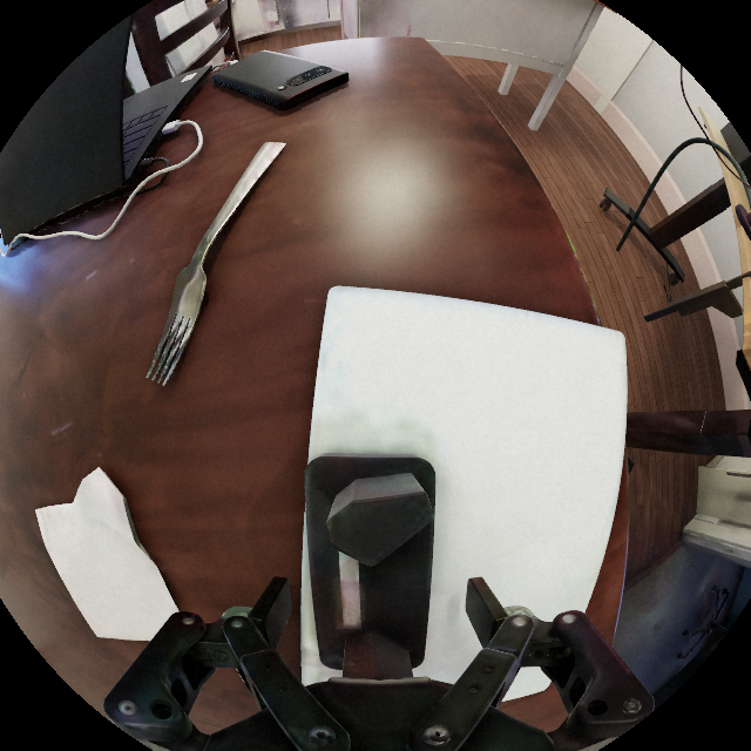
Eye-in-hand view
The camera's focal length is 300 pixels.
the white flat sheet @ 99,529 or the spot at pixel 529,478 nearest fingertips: spot at pixel 529,478
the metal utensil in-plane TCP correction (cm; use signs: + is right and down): (-11.5, -16.4)
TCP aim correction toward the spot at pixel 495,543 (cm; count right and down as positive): (+6.6, -1.5)
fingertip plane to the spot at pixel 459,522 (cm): 1.1
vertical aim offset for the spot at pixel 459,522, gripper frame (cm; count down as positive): -3.1
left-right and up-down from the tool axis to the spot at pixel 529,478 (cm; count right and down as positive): (+8.5, -5.2)
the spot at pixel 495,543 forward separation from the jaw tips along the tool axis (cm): 1.1
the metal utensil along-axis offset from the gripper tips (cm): 0.9
